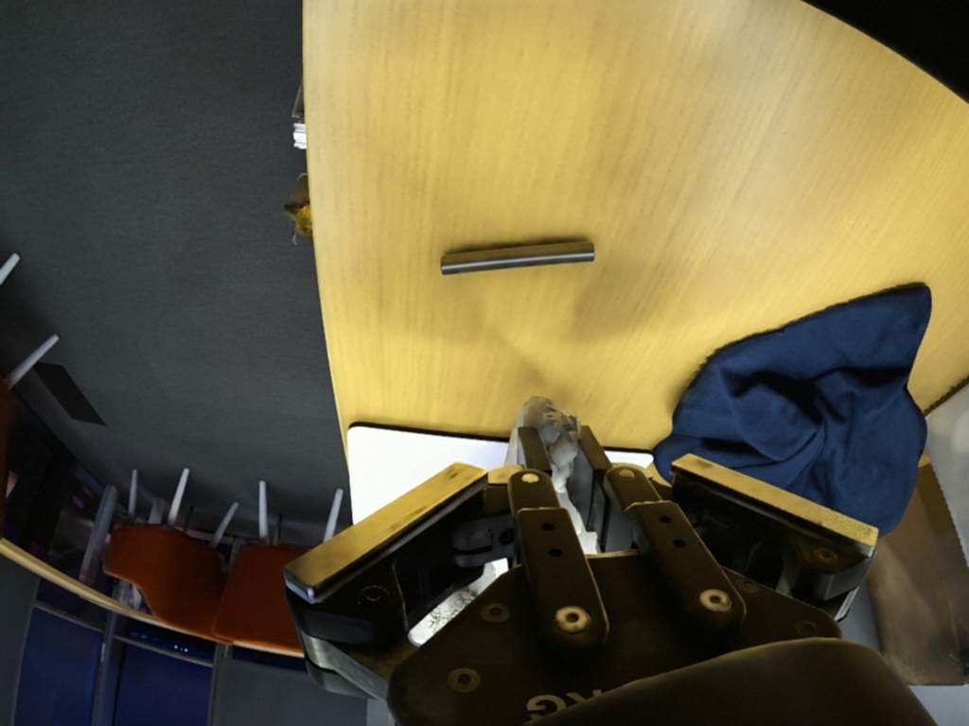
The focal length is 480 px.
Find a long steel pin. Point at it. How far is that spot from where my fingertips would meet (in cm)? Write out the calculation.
Where the fingertips would meet: at (551, 451), depth ≈ 17.1 cm
Long steel pin: at (555, 257), depth ≈ 17.5 cm
Forward = object depth − fingertip depth = 17.5 − 17.1 = 0.4 cm
Right of the fingertips ≈ 0.2 cm
Down from the fingertips ≈ -7.1 cm
Distance = √(forward² + right² + down²) = √(0.4² + 0.2² + (-7.1)²) = 7.1 cm
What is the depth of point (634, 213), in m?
0.168
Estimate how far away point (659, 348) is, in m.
0.228
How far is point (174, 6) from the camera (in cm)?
58.3
